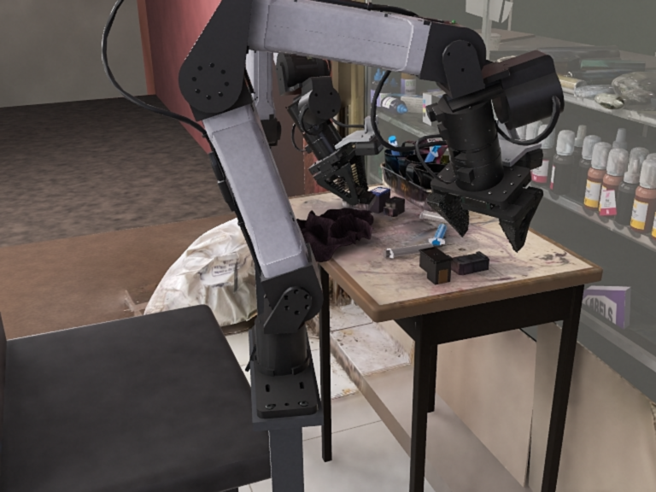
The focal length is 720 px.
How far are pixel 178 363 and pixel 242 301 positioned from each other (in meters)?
0.931

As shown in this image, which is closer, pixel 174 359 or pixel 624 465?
pixel 624 465

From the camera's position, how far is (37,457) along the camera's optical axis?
1.093 metres

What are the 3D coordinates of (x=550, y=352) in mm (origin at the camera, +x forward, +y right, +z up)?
(1389, 432, -206)

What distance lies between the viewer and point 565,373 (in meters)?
1.274

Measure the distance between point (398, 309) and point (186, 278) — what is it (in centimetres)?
130.0

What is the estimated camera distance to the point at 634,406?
1187 mm

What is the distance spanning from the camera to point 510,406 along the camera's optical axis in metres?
1.577

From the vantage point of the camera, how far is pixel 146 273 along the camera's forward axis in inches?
109.13

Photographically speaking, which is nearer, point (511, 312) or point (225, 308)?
point (511, 312)

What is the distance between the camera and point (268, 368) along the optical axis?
0.864 meters

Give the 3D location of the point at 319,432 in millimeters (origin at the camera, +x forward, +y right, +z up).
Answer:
(1861, -21, -485)

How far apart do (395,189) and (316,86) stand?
40.9 cm

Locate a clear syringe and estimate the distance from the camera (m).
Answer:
(412, 248), 1.223 m

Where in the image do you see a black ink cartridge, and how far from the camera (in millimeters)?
(437, 275), 1115 millimeters

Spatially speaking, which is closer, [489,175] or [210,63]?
[210,63]

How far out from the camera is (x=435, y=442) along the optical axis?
1.724 meters

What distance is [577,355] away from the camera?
130.5 centimetres

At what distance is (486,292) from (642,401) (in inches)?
13.06
